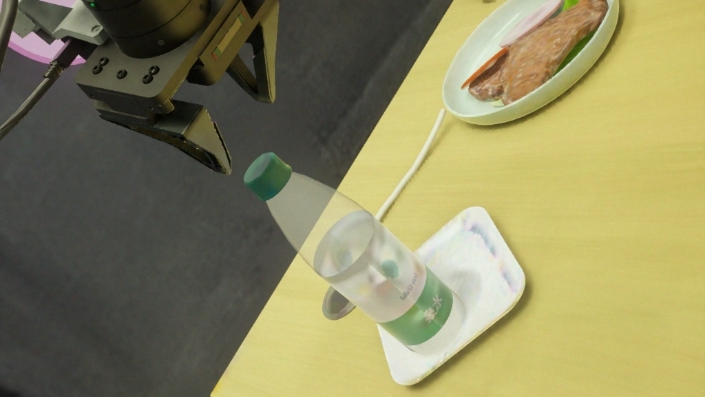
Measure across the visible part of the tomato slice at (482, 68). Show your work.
Physical size ~ 6.7 cm
Opposite edges: (460, 88), (508, 47)
Apparent size = sqrt((508 - 460)**2 + (88 - 47)**2) = 63 px
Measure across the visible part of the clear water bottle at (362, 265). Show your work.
Physical size ~ 6.1 cm
Opposite edges: (339, 292), (392, 233)
Apparent size = sqrt((392 - 339)**2 + (292 - 233)**2) = 79 px
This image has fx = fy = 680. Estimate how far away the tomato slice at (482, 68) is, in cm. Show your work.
Distance from the camera = focal length * physical size / apparent size = 680 * 6.7 / 63 = 72.3 cm
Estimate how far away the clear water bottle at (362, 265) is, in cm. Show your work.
Distance from the camera = focal length * physical size / apparent size = 680 * 6.1 / 79 = 52.5 cm
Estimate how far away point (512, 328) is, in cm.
53.2
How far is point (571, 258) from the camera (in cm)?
53.5
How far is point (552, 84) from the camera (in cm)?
65.4
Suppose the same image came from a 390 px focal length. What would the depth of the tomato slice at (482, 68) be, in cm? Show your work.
Distance from the camera = focal length * physical size / apparent size = 390 * 6.7 / 63 = 41.5 cm
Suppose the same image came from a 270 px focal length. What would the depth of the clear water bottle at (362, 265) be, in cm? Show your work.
Distance from the camera = focal length * physical size / apparent size = 270 * 6.1 / 79 = 20.8 cm
